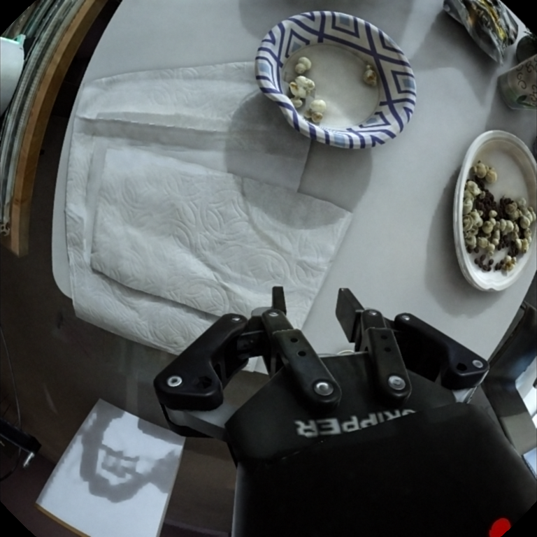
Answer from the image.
### Where does the point at (102, 90) sit, left or right, with respect to the gripper?
left

### how far left-right is the popcorn @ (306, 84) relative to the hand
Give it in m. Digits only. Count right as positive.
+0.007

### From the jaws, how far left or right is the smaller folded paper towel @ (213, 223) (m)? Digits only. Use signs: + is right.
-0.083

### From the gripper's perspective, how far above or below its aim is the popcorn @ (306, 84) (m)? Digits only. Positive means down.
-0.177

### what move, relative to the hand itself, reaches the patterned bowl @ (386, 108)
Give it in m. Digits only. Count right and down and forward as positive.
+0.088, -0.166, +0.072

### I'm aiming for the point at (347, 92): left or right from here?
right

### Along the tool's pointing axis, how far past the tip is the smaller folded paper towel @ (213, 223) (m)? Digits only.
0.092

### How far is the popcorn @ (306, 84) in front of your fingers, counting only the direction they point (m)? Digits only.
0.067

